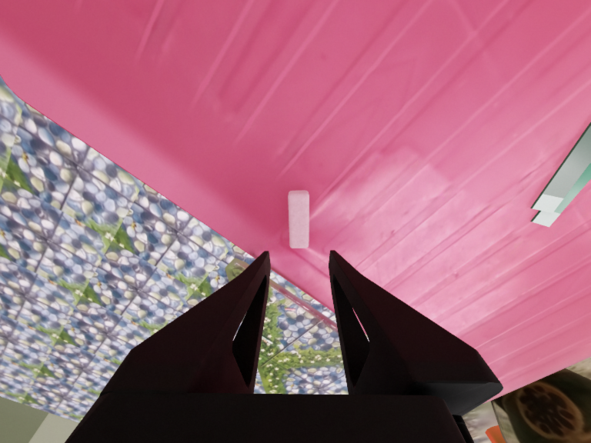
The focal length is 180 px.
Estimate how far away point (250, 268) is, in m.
0.086
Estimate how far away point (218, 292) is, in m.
0.066
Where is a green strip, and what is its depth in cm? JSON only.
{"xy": [544, 218], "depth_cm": 15.8}
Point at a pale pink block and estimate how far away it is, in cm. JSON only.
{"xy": [299, 208], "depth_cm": 14.4}
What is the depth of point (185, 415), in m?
0.033
